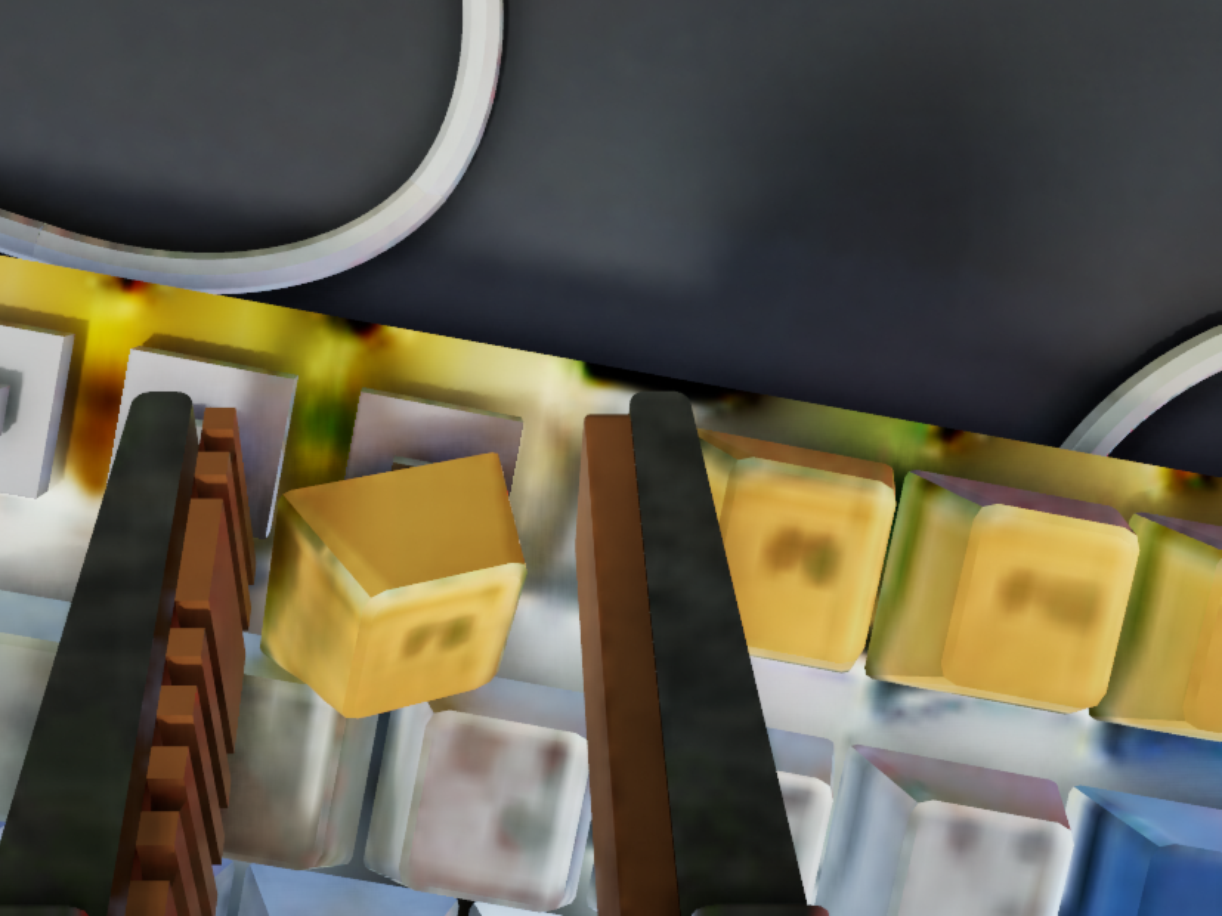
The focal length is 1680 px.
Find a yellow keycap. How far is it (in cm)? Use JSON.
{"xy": [383, 622], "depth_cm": 11.4}
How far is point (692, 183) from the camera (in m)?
0.158
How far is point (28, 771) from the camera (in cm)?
9.1
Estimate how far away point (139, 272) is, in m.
0.153
